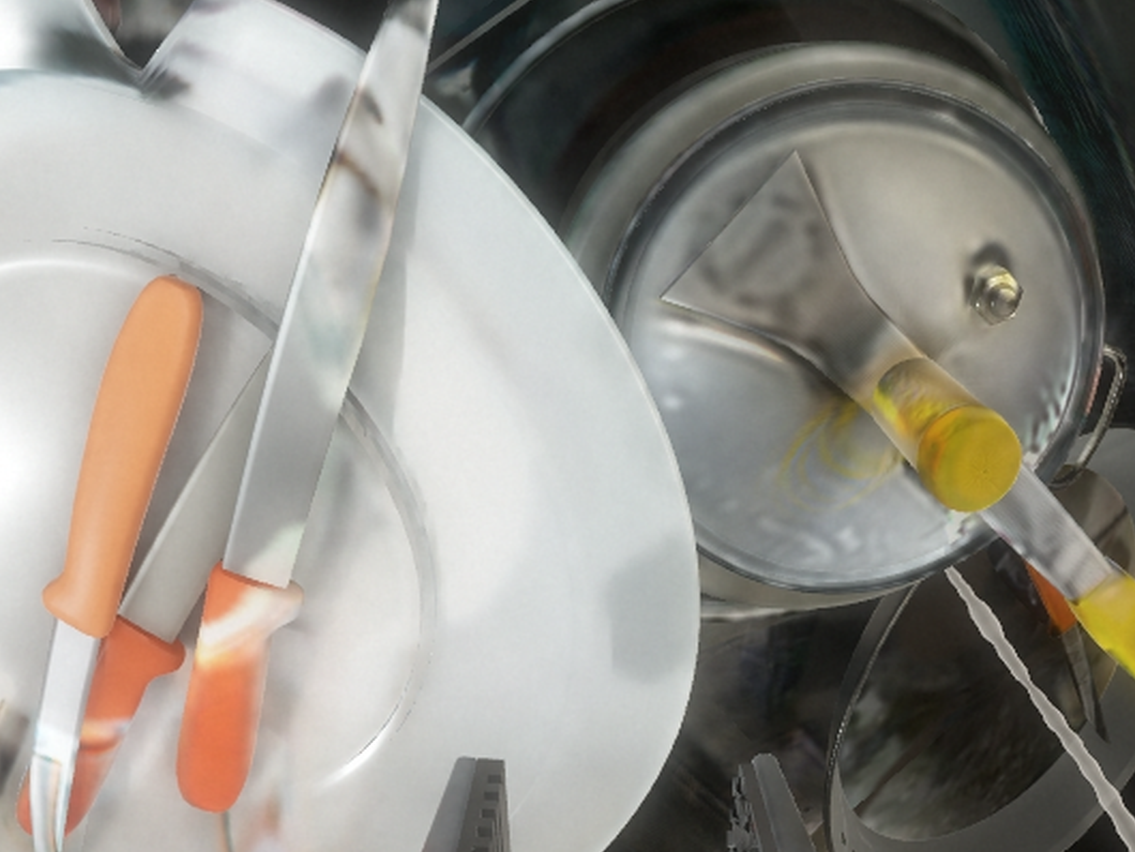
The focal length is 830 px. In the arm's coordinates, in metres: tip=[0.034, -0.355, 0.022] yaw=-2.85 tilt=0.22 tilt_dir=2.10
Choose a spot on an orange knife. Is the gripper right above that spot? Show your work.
Orange knife: at (279, 452)
Spot straight below the gripper: (603, 678)
Error right in the picture ≈ -0.051 m
Error up in the picture ≈ 0.048 m
Picture right, in the arm's axes = (cos(yaw), sin(yaw)) = (cos(-2.85), sin(-2.85)) = (-0.958, -0.287)
Picture up, in the arm's axes = (-sin(yaw), cos(yaw)) = (0.287, -0.958)
Move = error right × picture right + error up × picture up = -0.051 × (-0.958, -0.287) + 0.048 × (0.287, -0.958) = (0.063, -0.031) m
New position = tip + move = (0.034, -0.355) + (0.063, -0.031) = (0.097, -0.386) m
Length of the move = √(0.063² + (-0.031)²) = 0.070 m
Lined up (within 0.02 m)? 0.070 ≥ 0.02, so no
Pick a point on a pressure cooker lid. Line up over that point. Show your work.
Pressure cooker lid: at (876, 236)
Spot straight below the gripper: (603, 678)
Error right in the picture ≈ 0.070 m
Error up in the picture ≈ 0.067 m
Picture right, in the arm's axes = (cos(yaw), sin(yaw)) = (cos(-2.85), sin(-2.85)) = (-0.958, -0.287)
Picture up, in the arm's axes = (-sin(yaw), cos(yaw)) = (0.287, -0.958)
Move = error right × picture right + error up × picture up = 0.070 × (-0.958, -0.287) + 0.067 × (0.287, -0.958) = (-0.048, -0.084) m
New position = tip + move = (0.034, -0.355) + (-0.048, -0.084) = (-0.014, -0.439) m
Length of the move = √((-0.048)² + (-0.084)²) = 0.097 m
Lined up before the move (within 0.02 m)? 0.097 ≥ 0.02, so no
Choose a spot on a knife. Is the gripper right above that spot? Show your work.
Knife: at (133, 414)
Spot straight below the gripper: (603, 678)
Error right in the picture ≈ -0.082 m
Error up in the picture ≈ 0.051 m
Picture right, in the arm's axes = (cos(yaw), sin(yaw)) = (cos(-2.85), sin(-2.85)) = (-0.958, -0.287)
Picture up, in the arm's axes = (-sin(yaw), cos(yaw)) = (0.287, -0.958)
Move = error right × picture right + error up × picture up = -0.082 × (-0.958, -0.287) + 0.051 × (0.287, -0.958) = (0.093, -0.025) m
New position = tip + move = (0.034, -0.355) + (0.093, -0.025) = (0.127, -0.380) m
Length of the move = √(0.093² + (-0.025)²) = 0.096 m
Lined up (within 0.02 m)? 0.096 ≥ 0.02, so no
